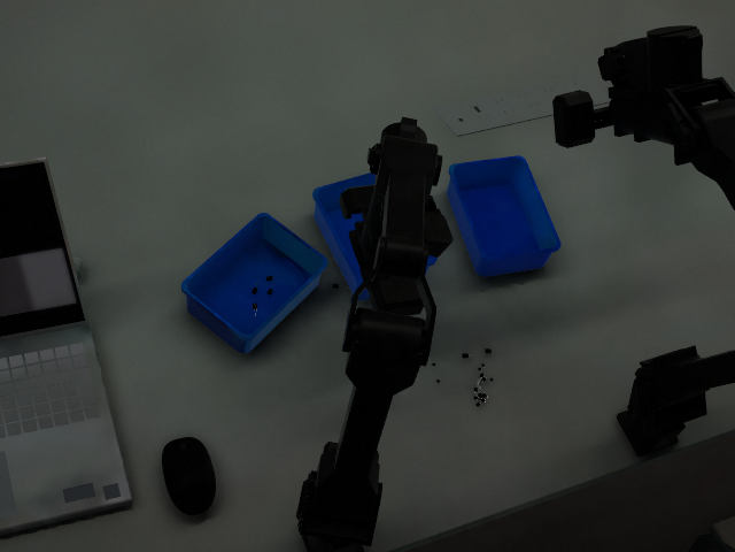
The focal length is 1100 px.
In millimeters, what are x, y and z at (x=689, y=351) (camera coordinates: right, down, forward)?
(402, 94, 1378)

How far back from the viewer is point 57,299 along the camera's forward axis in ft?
4.53

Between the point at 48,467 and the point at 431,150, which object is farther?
the point at 48,467

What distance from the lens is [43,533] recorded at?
129.5 centimetres

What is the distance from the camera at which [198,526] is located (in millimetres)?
1327

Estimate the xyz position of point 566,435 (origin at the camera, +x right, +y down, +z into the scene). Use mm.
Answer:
(265, 212, 1468)

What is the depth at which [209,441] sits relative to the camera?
1.39m

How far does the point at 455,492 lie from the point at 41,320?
0.56m

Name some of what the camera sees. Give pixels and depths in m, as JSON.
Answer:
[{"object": "blue plastic bin", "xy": [516, 211], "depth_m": 1.653}, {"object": "black computer mouse", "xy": [185, 485], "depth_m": 1.310}]

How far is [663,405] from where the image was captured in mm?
1372

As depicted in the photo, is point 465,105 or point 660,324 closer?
point 660,324

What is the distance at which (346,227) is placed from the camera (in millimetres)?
1590

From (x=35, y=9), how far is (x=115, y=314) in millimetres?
566

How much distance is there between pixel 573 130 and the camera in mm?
1312

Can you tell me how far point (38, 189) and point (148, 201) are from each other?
28.3 centimetres

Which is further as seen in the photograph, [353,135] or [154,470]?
[353,135]

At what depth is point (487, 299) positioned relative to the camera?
1.56 meters

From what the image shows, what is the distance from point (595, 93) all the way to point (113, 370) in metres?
0.91
